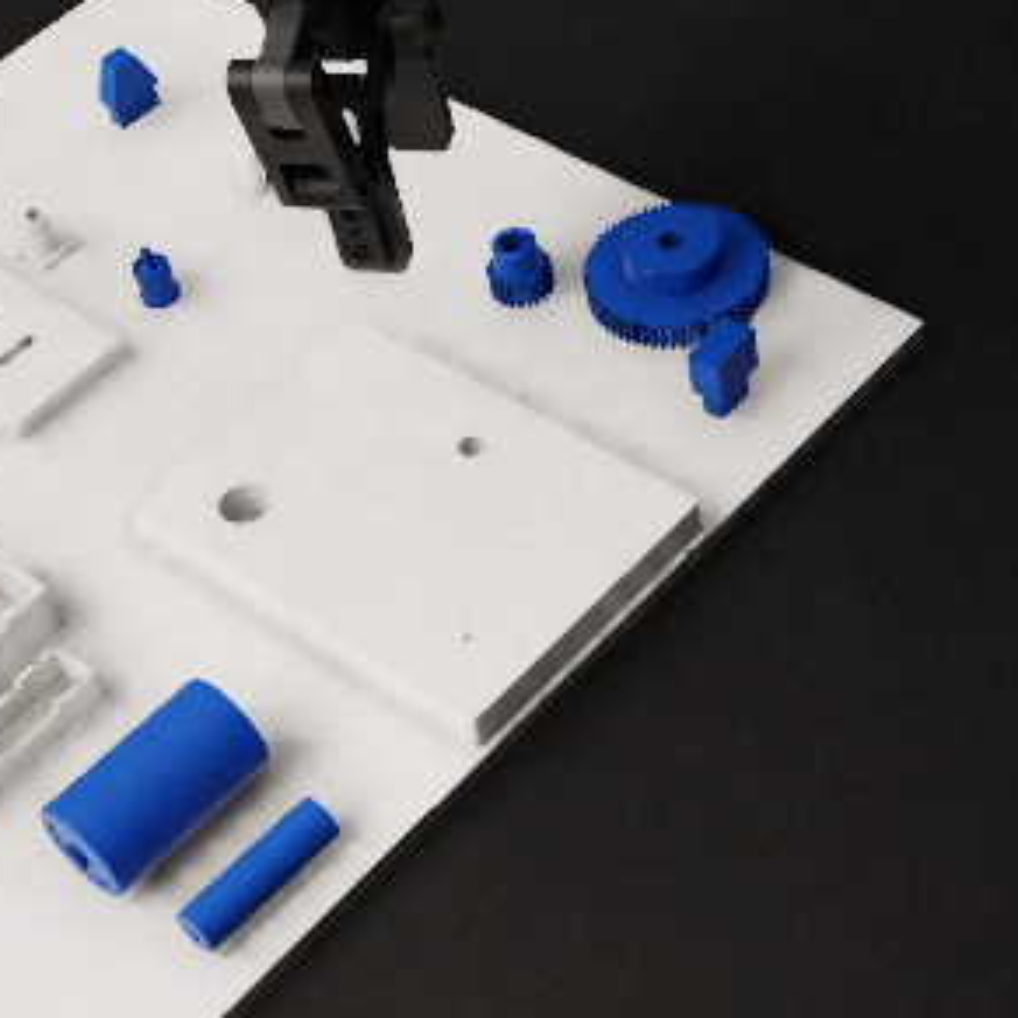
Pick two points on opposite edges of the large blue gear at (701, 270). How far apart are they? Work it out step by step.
True size ≈ 6.2 cm
Endpoints: (586, 293), (768, 257)
Size in the image = √((768 − 586)² + (293 − 257)²) = 186 px
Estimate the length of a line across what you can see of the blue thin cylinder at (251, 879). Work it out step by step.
True size ≈ 5.1 cm
Endpoints: (189, 937), (326, 812)
Size in the image = √((326 − 189)² + (937 − 812)²) = 185 px
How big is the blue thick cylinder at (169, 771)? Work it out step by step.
True size ≈ 6.3 cm
Endpoints: (70, 863), (241, 707)
Size in the image = √((241 − 70)² + (863 − 707)²) = 231 px
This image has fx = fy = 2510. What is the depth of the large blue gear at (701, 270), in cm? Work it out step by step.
Depth = focal length × true size ÷ size in the image = 2510 × 6.2 ÷ 186 = 83.7 cm
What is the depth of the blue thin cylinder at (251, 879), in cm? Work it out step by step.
Depth = focal length × true size ÷ size in the image = 2510 × 5.1 ÷ 185 = 69.2 cm
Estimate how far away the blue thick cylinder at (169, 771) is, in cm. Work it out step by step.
Depth = focal length × true size ÷ size in the image = 2510 × 6.3 ÷ 231 = 68.5 cm
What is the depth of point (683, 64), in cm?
93.6
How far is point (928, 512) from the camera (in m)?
0.783
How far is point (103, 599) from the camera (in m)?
0.785
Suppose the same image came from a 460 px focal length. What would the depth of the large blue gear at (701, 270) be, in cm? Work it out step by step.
Depth = focal length × true size ÷ size in the image = 460 × 6.2 ÷ 186 = 15.3 cm
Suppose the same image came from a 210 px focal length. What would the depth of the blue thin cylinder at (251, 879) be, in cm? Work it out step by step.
Depth = focal length × true size ÷ size in the image = 210 × 5.1 ÷ 185 = 5.8 cm
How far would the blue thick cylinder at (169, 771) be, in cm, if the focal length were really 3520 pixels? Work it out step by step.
Depth = focal length × true size ÷ size in the image = 3520 × 6.3 ÷ 231 = 96.0 cm
